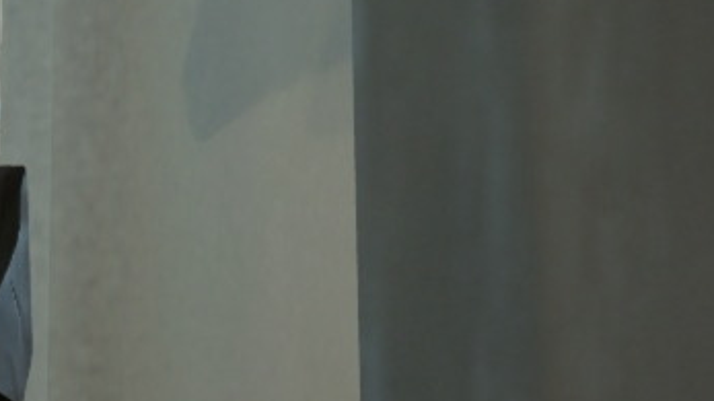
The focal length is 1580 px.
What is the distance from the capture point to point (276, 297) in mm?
158

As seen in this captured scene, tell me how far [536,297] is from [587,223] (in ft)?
0.051

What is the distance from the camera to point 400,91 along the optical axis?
11.55 inches

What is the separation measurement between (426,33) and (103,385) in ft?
0.441

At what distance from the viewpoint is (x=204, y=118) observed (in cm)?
16.8

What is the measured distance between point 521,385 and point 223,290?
0.116 metres

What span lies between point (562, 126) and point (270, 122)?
11.7cm

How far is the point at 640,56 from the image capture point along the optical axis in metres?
0.262

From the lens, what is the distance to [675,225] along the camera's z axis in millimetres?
255

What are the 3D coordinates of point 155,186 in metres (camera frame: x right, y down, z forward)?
(-0.022, -0.002, 0.172)

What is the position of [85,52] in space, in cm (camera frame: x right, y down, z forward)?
(-3.1, -1.7, 18.1)

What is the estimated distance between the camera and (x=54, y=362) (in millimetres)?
177

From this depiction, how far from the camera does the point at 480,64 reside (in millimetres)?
283

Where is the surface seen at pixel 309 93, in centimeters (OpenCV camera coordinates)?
(-0.5, -1.1, 15.7)

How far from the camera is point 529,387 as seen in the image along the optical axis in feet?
0.883

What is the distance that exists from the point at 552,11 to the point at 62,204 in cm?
12.1

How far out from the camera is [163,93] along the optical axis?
6.80 inches
